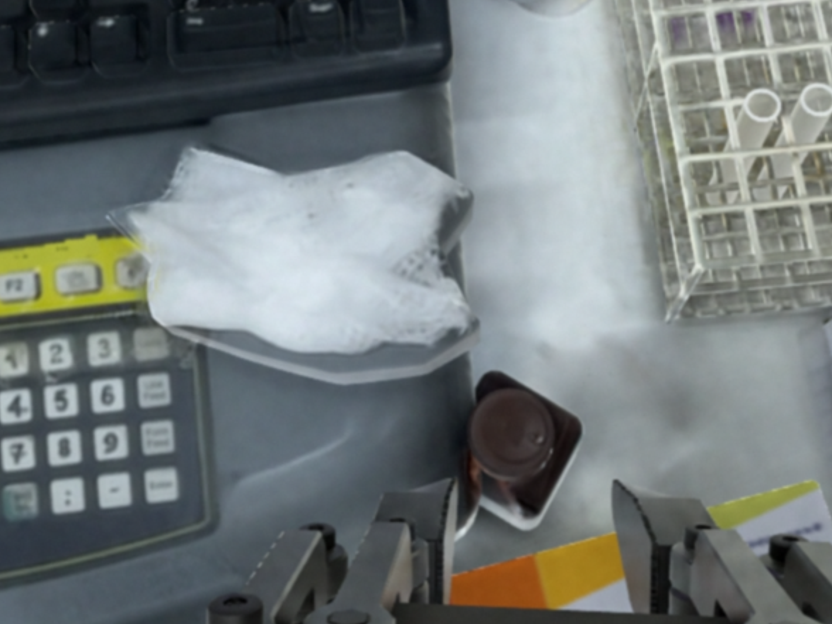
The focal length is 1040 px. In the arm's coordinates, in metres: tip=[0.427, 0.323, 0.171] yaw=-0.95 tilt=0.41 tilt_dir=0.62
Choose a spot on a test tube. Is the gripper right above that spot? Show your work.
Test tube: pixel (811, 99)
Spot straight below the gripper: (518, 539)
Gap right in the picture ≈ 0.096 m
Gap up in the picture ≈ 0.141 m
Picture right, in the arm's axes = (cos(yaw), sin(yaw)) = (cos(-0.95), sin(-0.95)) = (0.582, -0.813)
Picture up, in the arm's axes = (-sin(yaw), cos(yaw)) = (0.813, 0.582)
Move = gap right * picture right + gap up * picture up = 0.096 * (0.582, -0.813) + 0.141 * (0.813, 0.582) = (0.171, 0.004) m
New position = tip + move = (0.427, 0.323) + (0.171, 0.004) = (0.598, 0.327) m
Distance to move = sqrt(0.171^2 + 0.004^2) = 0.171 m
Lined up (within 0.02 m)? 0.171 >= 0.02, so no
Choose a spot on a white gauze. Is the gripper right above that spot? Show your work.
White gauze: pixel (368, 295)
Spot straight below the gripper: (518, 539)
Gap right in the picture ≈ -0.045 m
Gap up in the picture ≈ 0.058 m
Picture right, in the arm's axes = (cos(yaw), sin(yaw)) = (cos(-0.95), sin(-0.95)) = (0.582, -0.813)
Picture up, in the arm's axes = (-sin(yaw), cos(yaw)) = (0.813, 0.582)
Move = gap right * picture right + gap up * picture up = -0.045 * (0.582, -0.813) + 0.058 * (0.813, 0.582) = (0.021, 0.070) m
New position = tip + move = (0.427, 0.323) + (0.021, 0.070) = (0.448, 0.393) m
Distance to move = sqrt(0.021^2 + 0.070^2) = 0.073 m
Lined up (within 0.02 m)? 0.073 >= 0.02, so no
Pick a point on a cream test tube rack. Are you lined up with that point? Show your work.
Cream test tube rack: pixel (735, 13)
Spot straight below the gripper: (518, 539)
Gap right in the picture ≈ 0.080 m
Gap up in the picture ≈ 0.194 m
Picture right, in the arm's axes = (cos(yaw), sin(yaw)) = (cos(-0.95), sin(-0.95)) = (0.582, -0.813)
Picture up, in the arm's axes = (-sin(yaw), cos(yaw)) = (0.813, 0.582)
Move = gap right * picture right + gap up * picture up = 0.080 * (0.582, -0.813) + 0.194 * (0.813, 0.582) = (0.204, 0.048) m
New position = tip + move = (0.427, 0.323) + (0.204, 0.048) = (0.631, 0.371) m
Distance to move = sqrt(0.204^2 + 0.048^2) = 0.210 m
Lined up (within 0.02 m)? 0.210 >= 0.02, so no
